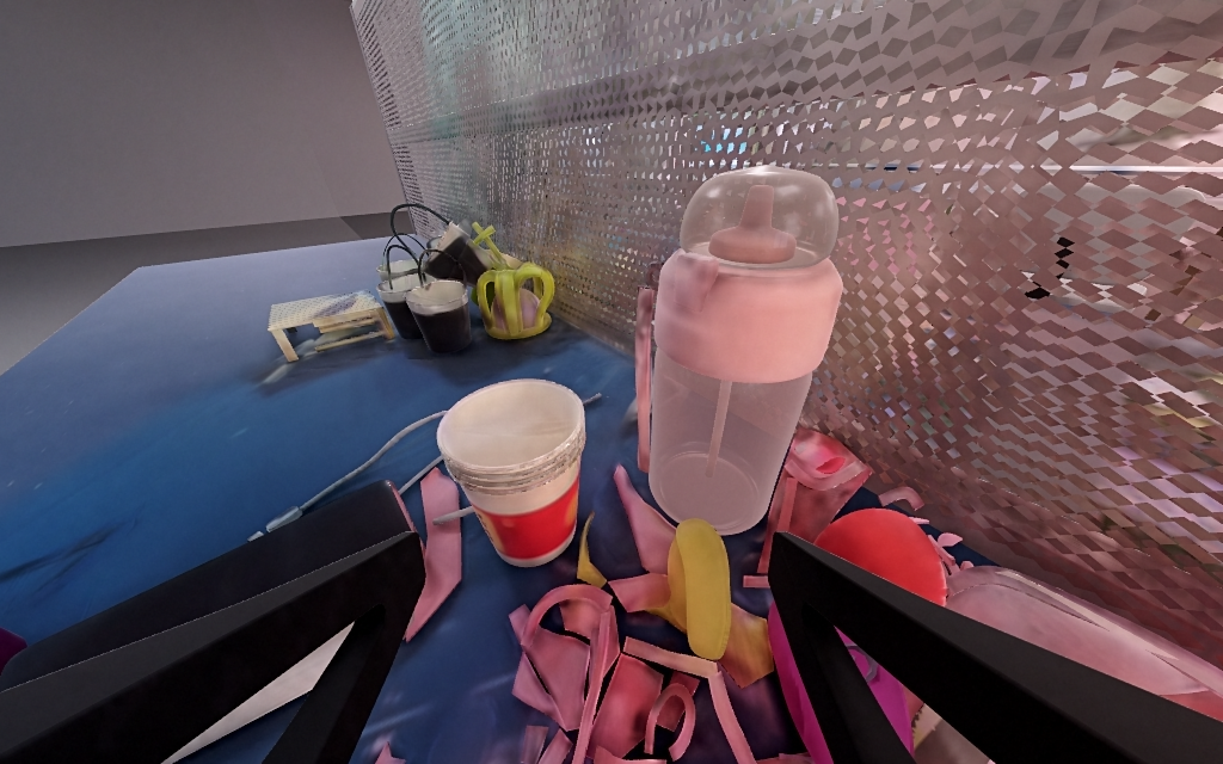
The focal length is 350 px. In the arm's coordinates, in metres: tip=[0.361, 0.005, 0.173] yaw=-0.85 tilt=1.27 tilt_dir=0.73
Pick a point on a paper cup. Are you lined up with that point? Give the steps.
Paper cup: pixel (540, 425)
Spot straight below the gripper: (607, 719)
Gap right in the picture ≈ -0.043 m
Gap up in the picture ≈ 0.127 m
Picture right, in the arm's axes = (cos(yaw), sin(yaw)) = (cos(-0.85), sin(-0.85)) = (0.660, -0.751)
Picture up, in the arm's axes = (-sin(yaw), cos(yaw)) = (0.751, 0.660)
Move = gap right * picture right + gap up * picture up = -0.043 * (0.660, -0.751) + 0.127 * (0.751, 0.660) = (0.067, 0.116) m
New position = tip + move = (0.361, 0.005) + (0.067, 0.116) = (0.428, 0.121) m
Length of the move = sqrt(0.067^2 + 0.116^2) = 0.134 m
Lined up (within 0.02 m)? 0.134 >= 0.02, so no
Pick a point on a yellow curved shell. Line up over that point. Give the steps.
Yellow curved shell: pixel (710, 603)
Spot straight below the gripper: (607, 719)
Gap right in the picture ≈ 0.046 m
Gap up in the picture ≈ 0.030 m
Picture right, in the arm's axes = (cos(yaw), sin(yaw)) = (cos(-0.85), sin(-0.85)) = (0.660, -0.751)
Picture up, in the arm's axes = (-sin(yaw), cos(yaw)) = (0.751, 0.660)
Move = gap right * picture right + gap up * picture up = 0.046 * (0.660, -0.751) + 0.030 * (0.751, 0.660) = (0.053, -0.015) m
New position = tip + move = (0.361, 0.005) + (0.053, -0.015) = (0.414, -0.010) m
Length of the move = sqrt(0.053^2 + (-0.015)^2) = 0.055 m
Lined up before the move (within 0.02 m)? 0.055 >= 0.02, so no
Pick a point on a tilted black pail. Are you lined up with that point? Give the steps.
Tilted black pail: pixel (471, 254)
Spot straight below the gripper: (607, 719)
Gap right in the picture ≈ -0.173 m
Gap up in the picture ≈ 0.412 m
Picture right, in the arm's axes = (cos(yaw), sin(yaw)) = (cos(-0.85), sin(-0.85)) = (0.660, -0.751)
Picture up, in the arm's axes = (-sin(yaw), cos(yaw)) = (0.751, 0.660)
Move = gap right * picture right + gap up * picture up = -0.173 * (0.660, -0.751) + 0.412 * (0.751, 0.660) = (0.195, 0.402) m
New position = tip + move = (0.361, 0.005) + (0.195, 0.402) = (0.556, 0.407) m
Length of the move = sqrt(0.195^2 + 0.402^2) = 0.447 m
Lined up (within 0.02 m)? 0.447 >= 0.02, so no
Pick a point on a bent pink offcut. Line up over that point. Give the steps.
Bent pink offcut: pixel (441, 497)
Spot straight below the gripper: (607, 719)
Gap right in the picture ≈ -0.120 m
Gap up in the picture ≈ 0.118 m
Picture right, in the arm's axes = (cos(yaw), sin(yaw)) = (cos(-0.85), sin(-0.85)) = (0.660, -0.751)
Picture up, in the arm's axes = (-sin(yaw), cos(yaw)) = (0.751, 0.660)
Move = gap right * picture right + gap up * picture up = -0.120 * (0.660, -0.751) + 0.118 * (0.751, 0.660) = (0.009, 0.168) m
New position = tip + move = (0.361, 0.005) + (0.009, 0.168) = (0.370, 0.173) m
Length of the move = sqrt(0.009^2 + 0.168^2) = 0.168 m
Lined up before the move (within 0.02 m)? 0.168 >= 0.02, so no
